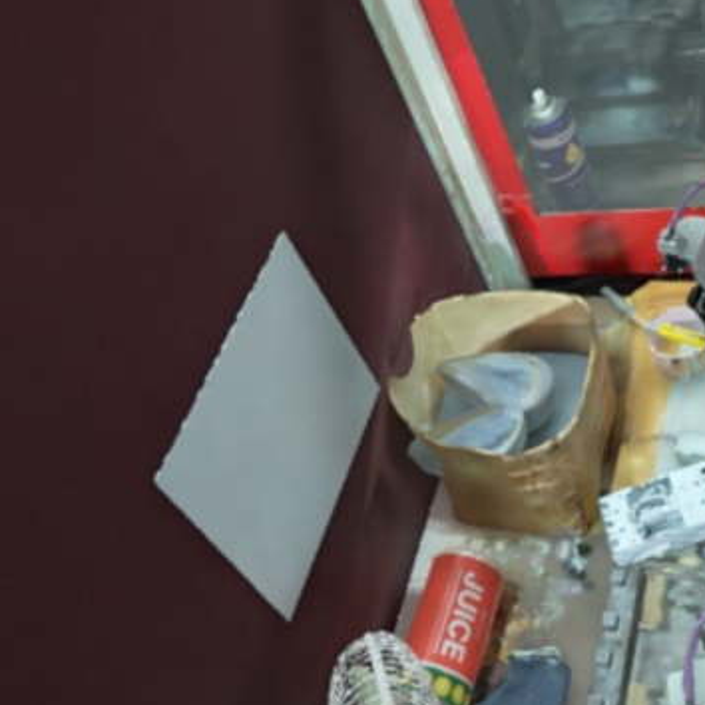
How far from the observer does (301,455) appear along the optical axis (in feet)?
3.685

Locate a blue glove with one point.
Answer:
(534, 684)

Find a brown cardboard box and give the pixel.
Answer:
[496, 486]

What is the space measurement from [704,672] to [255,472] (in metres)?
0.475

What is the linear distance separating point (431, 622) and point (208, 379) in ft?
1.319

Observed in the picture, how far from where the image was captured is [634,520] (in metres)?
1.139

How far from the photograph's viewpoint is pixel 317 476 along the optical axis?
1.151 metres

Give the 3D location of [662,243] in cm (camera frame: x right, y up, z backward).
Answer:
(30.6, 10.7, -102.3)

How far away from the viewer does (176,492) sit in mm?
953

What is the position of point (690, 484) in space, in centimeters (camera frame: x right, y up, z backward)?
(36.8, -14.5, -113.3)

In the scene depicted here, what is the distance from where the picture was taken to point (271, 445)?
42.38 inches

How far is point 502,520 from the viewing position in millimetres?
1298

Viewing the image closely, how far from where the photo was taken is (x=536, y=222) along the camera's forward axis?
4.915ft

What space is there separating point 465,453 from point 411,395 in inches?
6.47

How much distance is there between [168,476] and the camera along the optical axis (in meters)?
0.943
